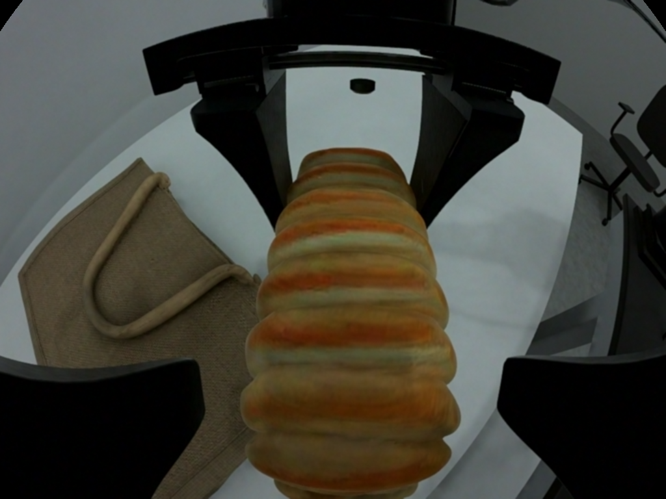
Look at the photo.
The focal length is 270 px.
The long bread located at column 379, row 433 is less than 13 centimetres from camera, true? yep
Which has the lower depth value, the surface at column 423, row 321 or the surface at column 206, row 382? the surface at column 423, row 321
Who's farther from the camera here, the surface at column 432, row 390 or the surface at column 559, row 294? the surface at column 559, row 294
which is nearer, the surface at column 600, row 253 or the surface at column 386, row 238 the surface at column 386, row 238
Given 9.8 centimetres, is the surface at column 629, row 301 nearer the camera than that? nope
